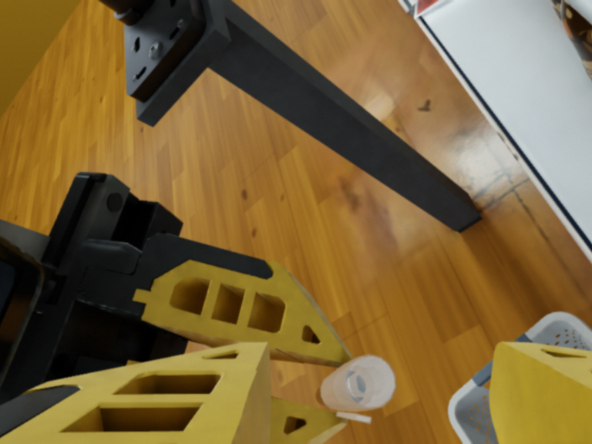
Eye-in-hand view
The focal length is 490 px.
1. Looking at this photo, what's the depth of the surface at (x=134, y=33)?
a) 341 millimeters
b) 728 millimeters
a
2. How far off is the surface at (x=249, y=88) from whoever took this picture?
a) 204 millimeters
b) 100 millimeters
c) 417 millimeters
c
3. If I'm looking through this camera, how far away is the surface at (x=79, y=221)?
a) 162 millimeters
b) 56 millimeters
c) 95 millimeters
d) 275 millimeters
a
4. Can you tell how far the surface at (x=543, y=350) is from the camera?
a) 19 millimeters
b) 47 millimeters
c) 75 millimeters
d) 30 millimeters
c
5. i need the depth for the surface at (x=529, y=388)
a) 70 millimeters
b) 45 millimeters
a
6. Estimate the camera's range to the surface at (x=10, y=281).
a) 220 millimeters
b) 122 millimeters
b
